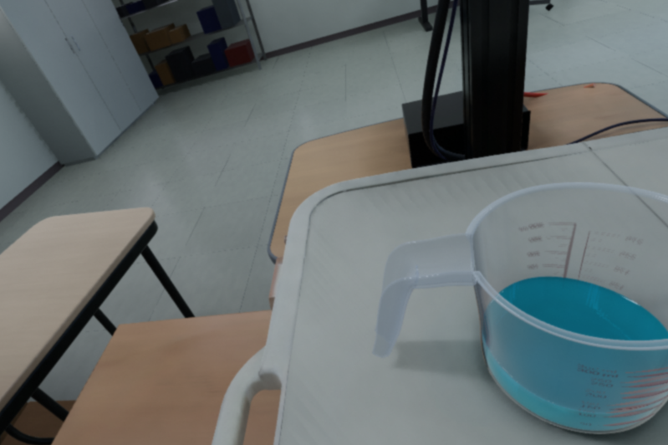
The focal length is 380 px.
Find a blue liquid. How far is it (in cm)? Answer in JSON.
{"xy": [574, 345], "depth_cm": 13.4}
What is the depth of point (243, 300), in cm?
169.3
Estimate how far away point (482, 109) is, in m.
0.506
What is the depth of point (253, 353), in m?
0.538
